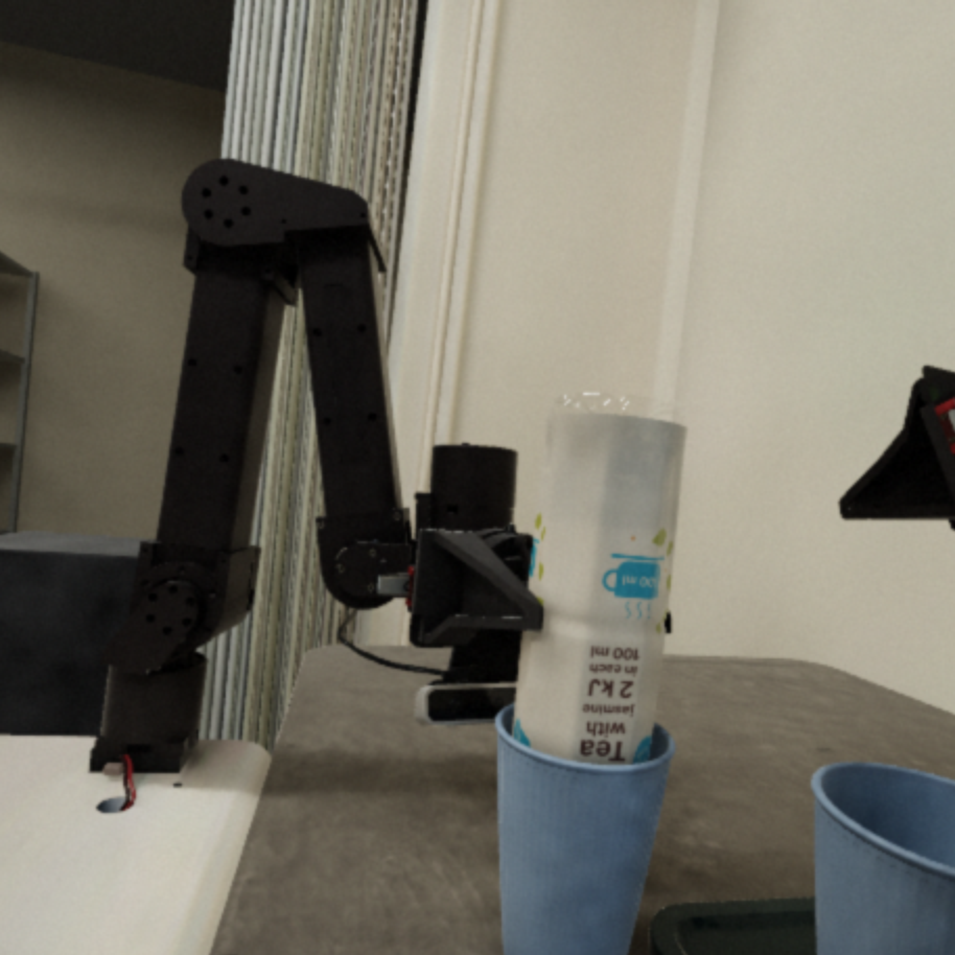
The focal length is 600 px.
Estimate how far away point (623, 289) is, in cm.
146.7
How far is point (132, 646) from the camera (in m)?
0.389
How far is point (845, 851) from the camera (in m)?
0.206
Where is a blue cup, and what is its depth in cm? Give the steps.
Location: (598, 822)
Edge pixels: (499, 848), (647, 868)
Size in pixels = √((647 - 499)² + (868 - 848)²) = 149 px
Real size ≈ 6.4 cm
Depth = focal length × real size / size in pixels = 600 × 6.4 / 149 = 25.8 cm
